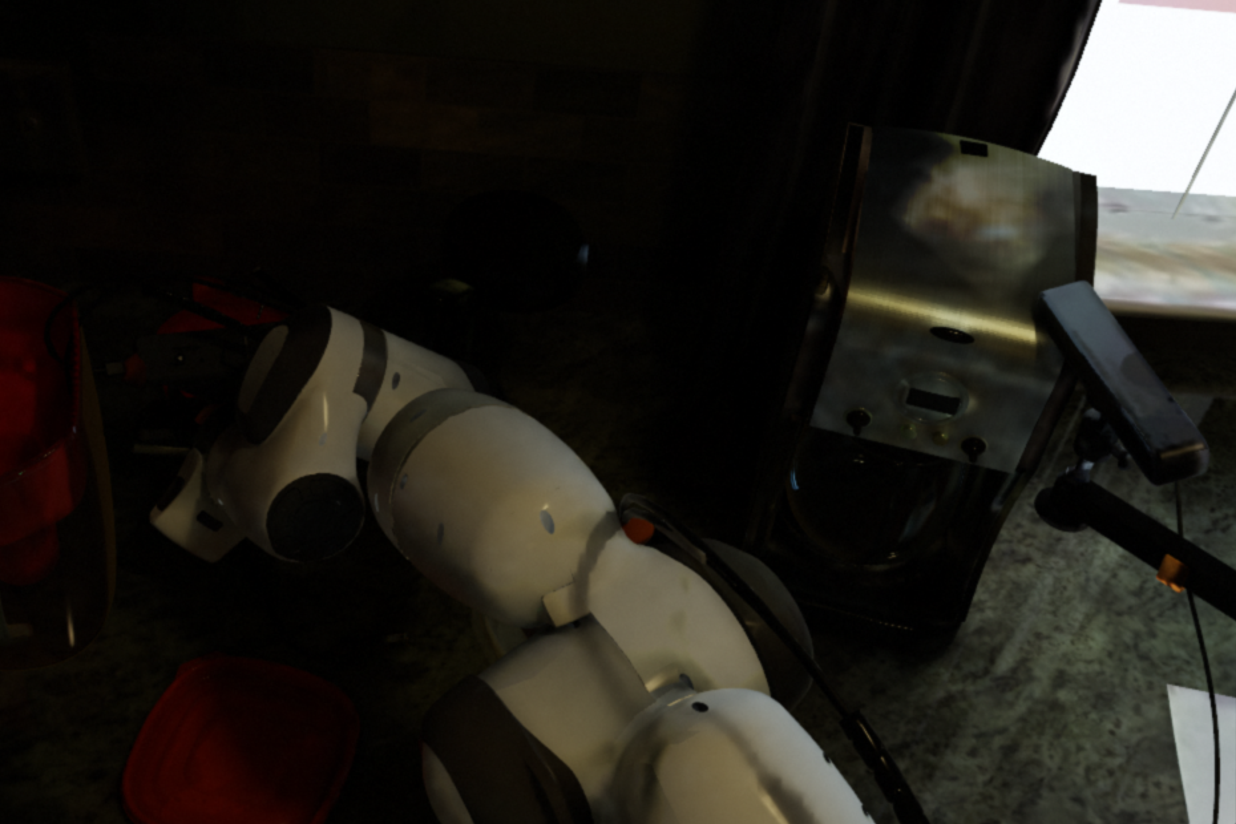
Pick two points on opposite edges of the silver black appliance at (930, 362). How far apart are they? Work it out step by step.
Physical span: about 41.9 cm
Edges: (853, 641), (992, 143)
Span in the image = sqrt((992 - 853)^2 + (641 - 143)^2) = 517 px
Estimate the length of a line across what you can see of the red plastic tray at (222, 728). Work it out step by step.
Physical span: about 15.8 cm
Edges: (143, 723), (339, 794)
Span in the image = sqrt((339 - 143)^2 + (794 - 723)^2) = 208 px
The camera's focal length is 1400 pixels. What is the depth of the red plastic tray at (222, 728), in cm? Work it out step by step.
Distance from the camera = focal length * physical span / span in the image = 1400 * 15.8 / 208 = 106.3 cm
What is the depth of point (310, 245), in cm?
137.6
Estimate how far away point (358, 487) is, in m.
0.981
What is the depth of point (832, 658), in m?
1.172
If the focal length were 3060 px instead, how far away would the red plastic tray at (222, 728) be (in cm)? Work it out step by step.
Distance from the camera = focal length * physical span / span in the image = 3060 * 15.8 / 208 = 232.4 cm
